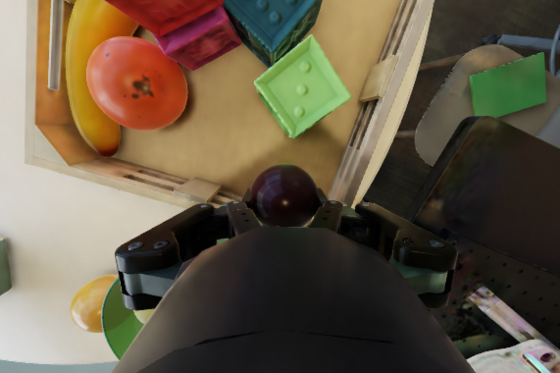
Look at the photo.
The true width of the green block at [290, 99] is 53 mm.
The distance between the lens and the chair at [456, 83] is 805 mm.
